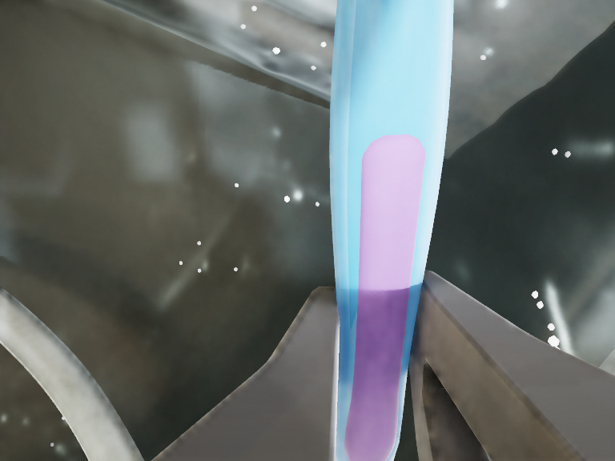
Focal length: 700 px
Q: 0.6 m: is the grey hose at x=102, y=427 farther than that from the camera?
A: No
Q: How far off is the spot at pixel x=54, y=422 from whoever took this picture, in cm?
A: 33.1
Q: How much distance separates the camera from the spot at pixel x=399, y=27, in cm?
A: 7.2
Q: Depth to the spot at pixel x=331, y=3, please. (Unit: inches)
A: 8.2
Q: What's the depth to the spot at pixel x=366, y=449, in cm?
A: 12.0
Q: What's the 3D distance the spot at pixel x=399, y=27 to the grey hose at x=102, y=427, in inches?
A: 8.6
